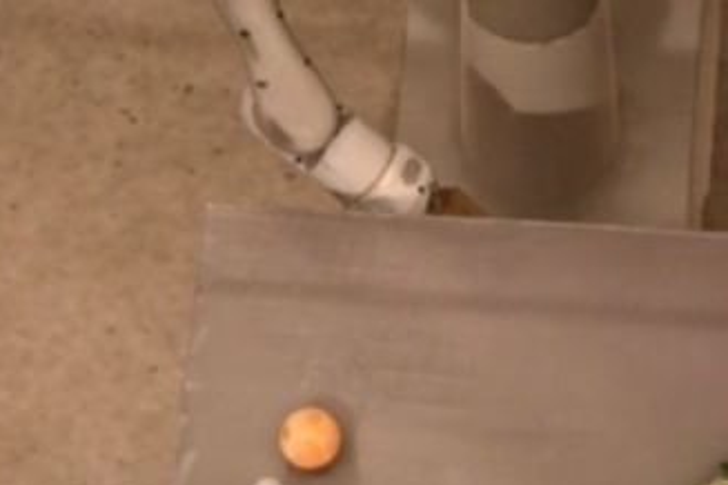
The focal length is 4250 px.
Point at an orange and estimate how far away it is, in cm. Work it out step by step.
Position in the image: (310, 432)
Endpoints: (310, 407), (310, 469)
Size in the image = 469 − 407 = 62 px
Real size ≈ 5.9 cm
Distance from the camera = focal length × real size / size in the image = 4250 × 5.9 / 62 = 404.4 cm
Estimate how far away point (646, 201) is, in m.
4.853
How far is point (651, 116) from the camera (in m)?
4.893
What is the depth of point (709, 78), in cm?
504.7
